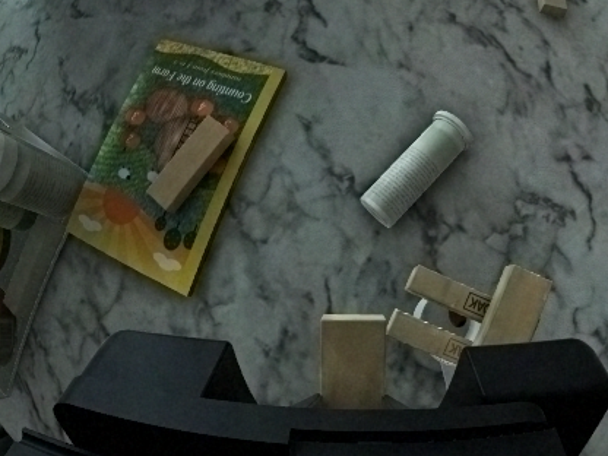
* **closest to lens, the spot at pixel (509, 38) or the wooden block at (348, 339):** the wooden block at (348, 339)
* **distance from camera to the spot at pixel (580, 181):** 0.263m
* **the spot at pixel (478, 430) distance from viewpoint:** 0.036m
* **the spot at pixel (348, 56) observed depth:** 0.312m
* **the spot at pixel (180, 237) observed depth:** 0.300m
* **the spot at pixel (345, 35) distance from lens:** 0.316m
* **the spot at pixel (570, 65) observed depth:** 0.279m
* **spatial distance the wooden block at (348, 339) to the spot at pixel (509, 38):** 0.296m
